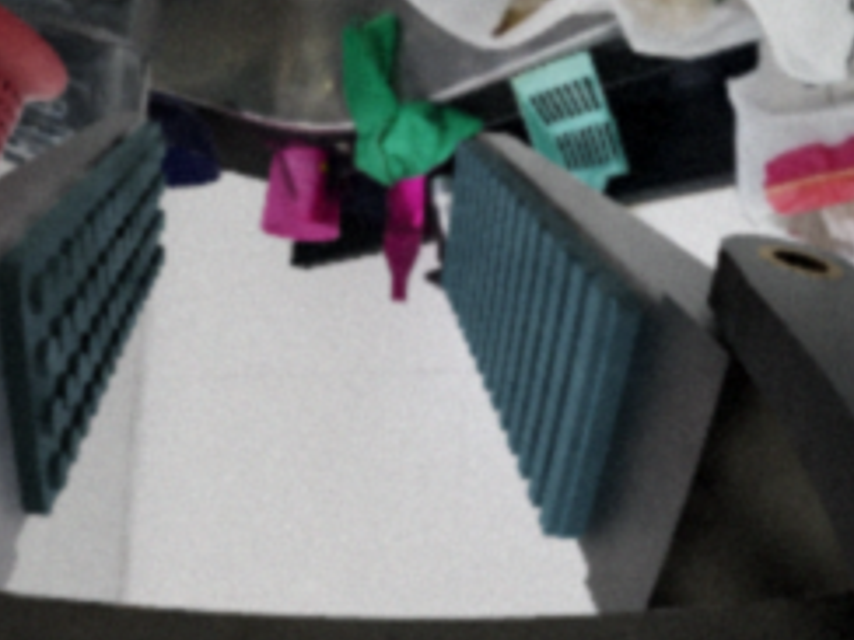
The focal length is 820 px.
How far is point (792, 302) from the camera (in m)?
0.038
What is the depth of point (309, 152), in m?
0.940
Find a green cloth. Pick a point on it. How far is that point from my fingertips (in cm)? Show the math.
Where the fingertips would meet: pixel (308, 205), depth ~ 11.2 cm
Green cloth: pixel (400, 120), depth ~ 79.8 cm
Forward = object depth - fingertip depth = 79.8 - 11.2 = 68.6 cm
Right of the fingertips ~ 9.0 cm
Down from the fingertips ~ -18.6 cm
Distance = sqrt(forward**2 + right**2 + down**2) = sqrt(68.6**2 + 9.0**2 + (-18.6)**2) = 71.6 cm
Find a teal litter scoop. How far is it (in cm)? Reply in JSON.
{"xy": [572, 75], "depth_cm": 66.0}
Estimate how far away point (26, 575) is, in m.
1.374
